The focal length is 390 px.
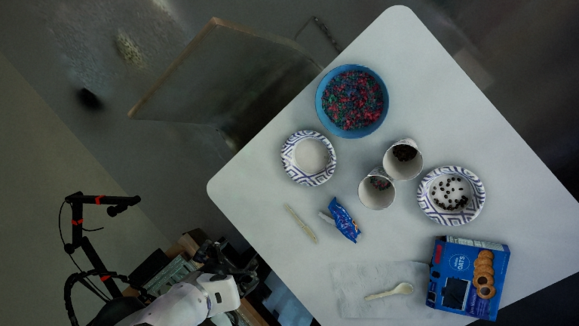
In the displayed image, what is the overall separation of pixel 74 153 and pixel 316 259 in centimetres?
187.2

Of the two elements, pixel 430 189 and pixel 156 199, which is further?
pixel 156 199

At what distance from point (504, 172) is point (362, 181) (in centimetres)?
33.4

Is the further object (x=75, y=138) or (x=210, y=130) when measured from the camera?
(x=75, y=138)

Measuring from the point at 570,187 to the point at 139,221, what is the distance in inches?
84.24

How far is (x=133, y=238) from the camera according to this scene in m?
2.40

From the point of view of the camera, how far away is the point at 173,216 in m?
2.25

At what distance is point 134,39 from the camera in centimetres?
201.0

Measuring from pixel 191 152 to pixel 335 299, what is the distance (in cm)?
122.5

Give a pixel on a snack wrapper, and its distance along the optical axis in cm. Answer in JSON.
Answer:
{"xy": [347, 229], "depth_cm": 104.1}

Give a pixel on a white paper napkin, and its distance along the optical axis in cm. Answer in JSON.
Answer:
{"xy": [351, 290], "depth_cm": 113.7}

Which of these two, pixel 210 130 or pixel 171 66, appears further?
pixel 210 130

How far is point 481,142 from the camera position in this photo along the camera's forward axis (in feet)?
3.00

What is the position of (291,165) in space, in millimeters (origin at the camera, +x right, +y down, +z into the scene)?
(5, 7, 1066)

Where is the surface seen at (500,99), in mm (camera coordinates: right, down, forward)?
(829, -250, 1540)

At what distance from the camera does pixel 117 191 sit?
7.662 feet

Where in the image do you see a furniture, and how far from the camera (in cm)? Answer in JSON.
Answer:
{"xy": [240, 78], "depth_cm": 128.2}

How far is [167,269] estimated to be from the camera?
131.9cm

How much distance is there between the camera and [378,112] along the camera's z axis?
0.93 metres

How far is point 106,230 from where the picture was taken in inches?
96.77

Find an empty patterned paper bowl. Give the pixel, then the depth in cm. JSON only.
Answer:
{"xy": [316, 156], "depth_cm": 105.4}

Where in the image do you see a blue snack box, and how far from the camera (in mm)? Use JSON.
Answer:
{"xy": [468, 275], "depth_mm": 970}

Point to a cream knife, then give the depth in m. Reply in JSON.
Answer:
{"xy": [295, 217], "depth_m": 1.126}
